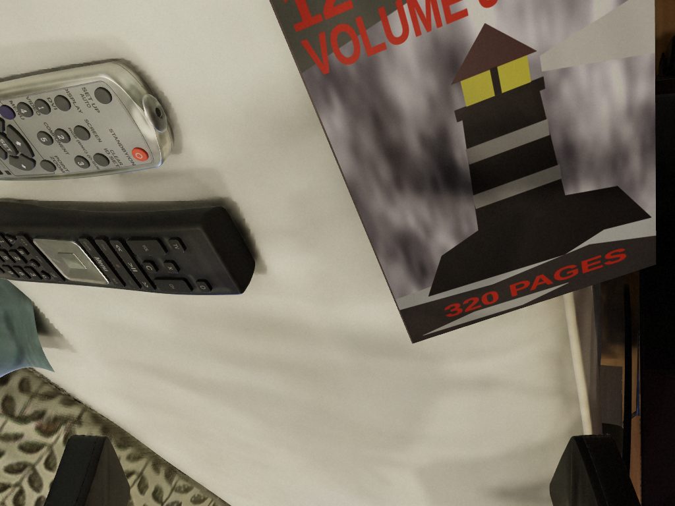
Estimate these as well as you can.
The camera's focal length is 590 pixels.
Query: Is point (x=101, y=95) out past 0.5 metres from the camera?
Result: no
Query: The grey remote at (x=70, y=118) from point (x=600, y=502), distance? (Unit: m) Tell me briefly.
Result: Just about 0.231 metres.
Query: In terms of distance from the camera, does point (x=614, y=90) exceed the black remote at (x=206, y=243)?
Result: no
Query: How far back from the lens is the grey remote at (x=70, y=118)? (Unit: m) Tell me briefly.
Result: Maybe 0.243 metres.
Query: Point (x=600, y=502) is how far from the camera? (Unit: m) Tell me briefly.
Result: Looks like 0.099 metres.
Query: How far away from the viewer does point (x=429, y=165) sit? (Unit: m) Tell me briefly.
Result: Depth: 0.198 metres.
